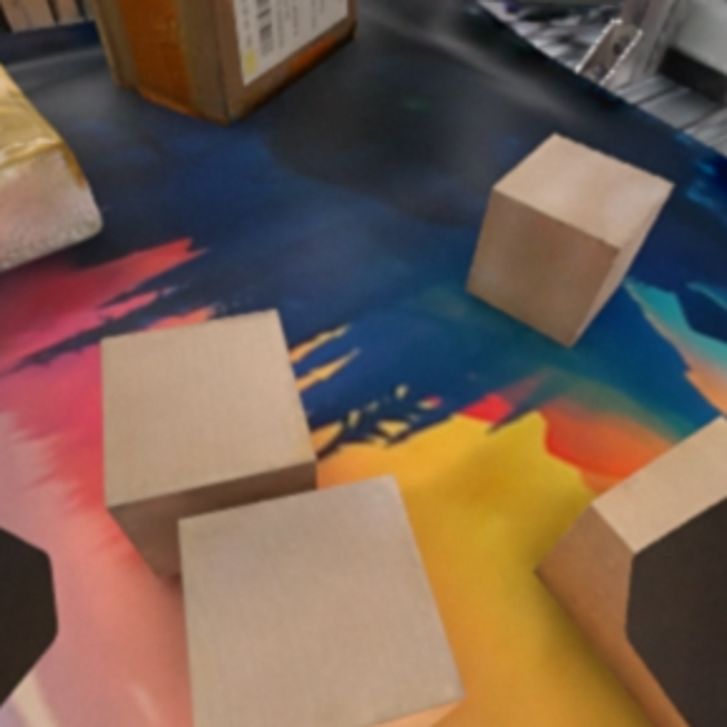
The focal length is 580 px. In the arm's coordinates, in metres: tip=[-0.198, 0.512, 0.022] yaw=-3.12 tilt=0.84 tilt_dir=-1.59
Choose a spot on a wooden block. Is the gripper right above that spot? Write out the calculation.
Wooden block: at (288, 682)
Spot straight below the gripper: (336, 684)
Error right in the image: about -0.011 m
Error up in the image: about 0.000 m
Image right, in the arm's axes = (cos(yaw), sin(yaw)) = (cos(-3.12), sin(-3.12)) = (-1.000, -0.022)
Image up, in the arm's axes = (-sin(yaw), cos(yaw)) = (0.022, -1.000)
Move = error right * image right + error up * image up = -0.011 * (-1.000, -0.022) + 0.000 * (0.022, -1.000) = (0.011, 0.000) m
Goal = tip + move = (-0.198, 0.512) + (0.011, 0.000) = (-0.187, 0.512) m
Distance to move = sqrt(0.011^2 + 0.000^2) = 0.011 m
Lined up (within 0.02 m)? 0.011 < 0.02, so yes
